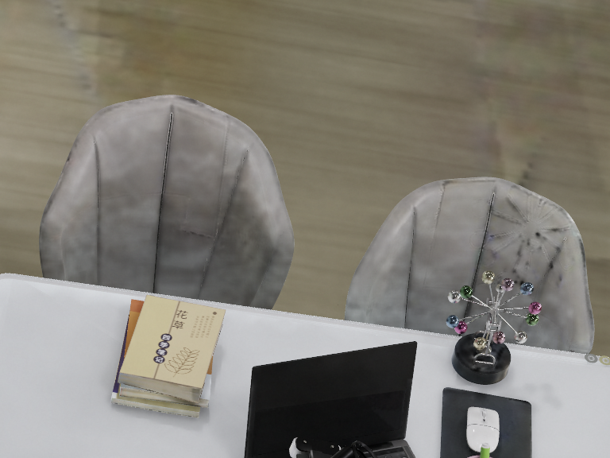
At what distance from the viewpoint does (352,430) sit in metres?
3.832

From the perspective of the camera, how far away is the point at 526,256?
4.253m

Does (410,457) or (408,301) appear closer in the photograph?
(410,457)

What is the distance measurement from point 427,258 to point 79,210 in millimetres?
650

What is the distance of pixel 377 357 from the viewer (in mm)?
3772

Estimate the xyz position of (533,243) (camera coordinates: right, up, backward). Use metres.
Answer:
(0.422, -0.027, -4.244)

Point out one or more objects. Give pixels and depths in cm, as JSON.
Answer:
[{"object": "white computer mouse", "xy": [485, 430], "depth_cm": 390.2}, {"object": "thick yellow book", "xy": [178, 338], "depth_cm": 391.2}]

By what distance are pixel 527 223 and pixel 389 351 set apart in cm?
57.8

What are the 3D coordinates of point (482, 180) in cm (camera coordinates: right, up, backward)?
(32.8, 9.0, -424.1)

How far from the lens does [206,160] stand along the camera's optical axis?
14.052ft

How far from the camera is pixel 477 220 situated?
4.245 meters

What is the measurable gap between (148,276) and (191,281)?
83 mm

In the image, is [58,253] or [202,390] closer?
[202,390]

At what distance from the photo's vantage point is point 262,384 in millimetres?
3706

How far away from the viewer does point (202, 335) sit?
154.53 inches

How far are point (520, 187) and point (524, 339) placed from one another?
35.9 centimetres

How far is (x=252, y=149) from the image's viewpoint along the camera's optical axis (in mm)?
4254
